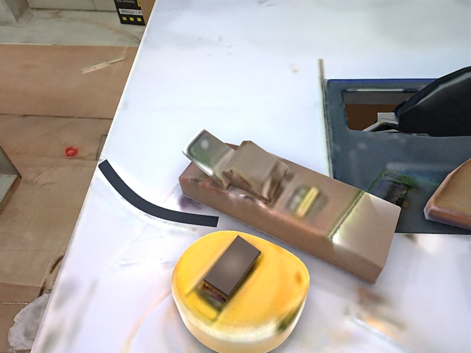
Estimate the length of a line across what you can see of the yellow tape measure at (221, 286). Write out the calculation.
Actual size ≈ 6.6 cm
Opposite edges: (175, 265), (297, 321)
Size in pixels = √((297 − 175)² + (321 − 265)²) = 134 px
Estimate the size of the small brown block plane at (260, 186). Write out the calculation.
Actual size ≈ 12.5 cm
Opposite edges: (182, 149), (390, 247)
Size in pixels = √((390 − 182)² + (247 − 149)²) = 230 px
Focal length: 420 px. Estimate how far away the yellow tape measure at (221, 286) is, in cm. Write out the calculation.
Distance from the camera = focal length × actual size ÷ size in pixels = 420 × 6.6 ÷ 134 = 20.7 cm
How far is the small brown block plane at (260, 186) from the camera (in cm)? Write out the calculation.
Distance from the camera = focal length × actual size ÷ size in pixels = 420 × 12.5 ÷ 230 = 22.8 cm
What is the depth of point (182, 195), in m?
0.277
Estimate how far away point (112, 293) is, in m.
0.238
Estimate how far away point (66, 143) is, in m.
1.420
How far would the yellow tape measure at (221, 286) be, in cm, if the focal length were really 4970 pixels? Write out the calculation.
Distance from the camera = focal length × actual size ÷ size in pixels = 4970 × 6.6 ÷ 134 = 244.8 cm
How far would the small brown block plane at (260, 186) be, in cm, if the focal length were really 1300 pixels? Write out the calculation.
Distance from the camera = focal length × actual size ÷ size in pixels = 1300 × 12.5 ÷ 230 = 70.7 cm
